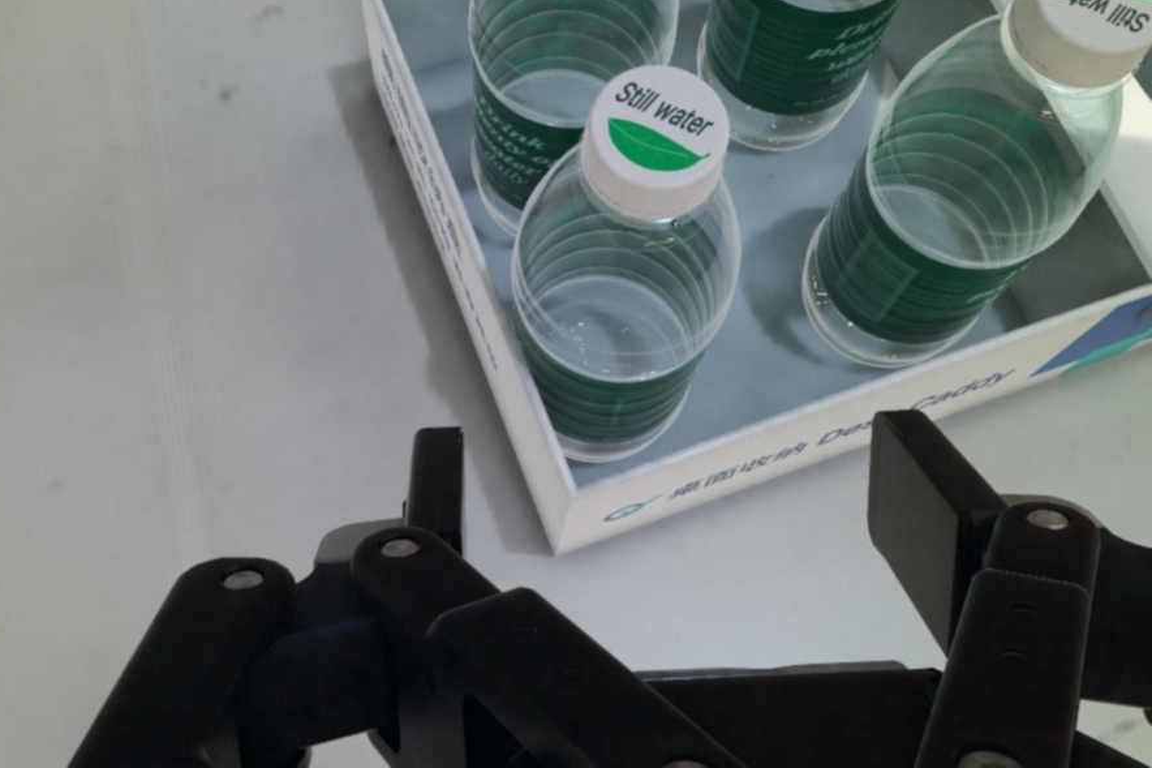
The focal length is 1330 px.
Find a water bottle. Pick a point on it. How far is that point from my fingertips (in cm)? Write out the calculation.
Where the fingertips would meet: pixel (663, 466), depth ≈ 21.3 cm
Water bottle: pixel (975, 147), depth ≈ 34.3 cm
Forward = object depth - fingertip depth = 34.3 - 21.3 = 13.0 cm
Right of the fingertips ≈ 9.8 cm
Down from the fingertips ≈ -7.1 cm
Distance = √(forward² + right² + down²) = √(13.0² + 9.8² + (-7.1)²) = 17.8 cm
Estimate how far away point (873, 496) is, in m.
0.207
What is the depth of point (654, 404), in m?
0.401
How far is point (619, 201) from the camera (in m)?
0.302
